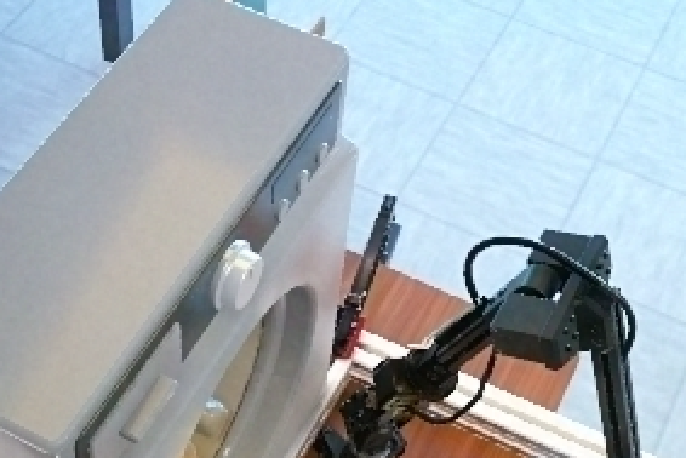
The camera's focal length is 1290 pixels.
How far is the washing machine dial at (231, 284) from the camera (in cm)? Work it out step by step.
Physical size: about 4.7 cm
Endpoints: (220, 309), (249, 250)
Size in pixels = sqrt((249 - 220)^2 + (309 - 250)^2) = 66 px
Distance from the camera = focal length * physical size / size in pixels = 1290 * 4.7 / 66 = 91.9 cm
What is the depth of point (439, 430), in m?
1.306
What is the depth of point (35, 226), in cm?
82.3
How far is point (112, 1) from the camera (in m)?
2.521
